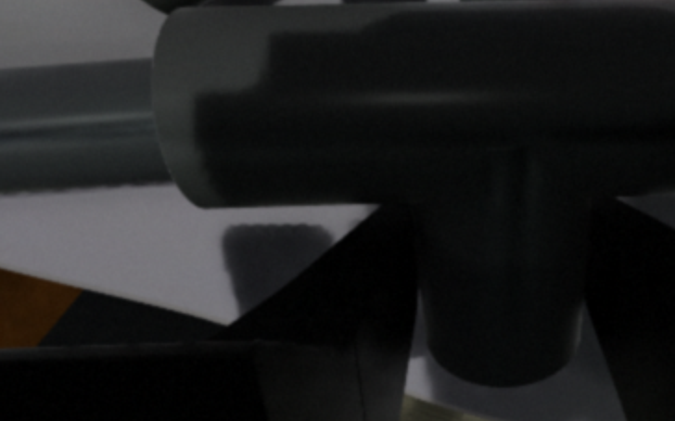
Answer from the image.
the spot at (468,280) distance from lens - 3.4 inches
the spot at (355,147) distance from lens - 3.0 inches
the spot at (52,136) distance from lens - 6.8 inches
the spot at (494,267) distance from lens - 3.3 inches
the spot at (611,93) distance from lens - 2.7 inches
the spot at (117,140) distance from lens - 6.6 inches
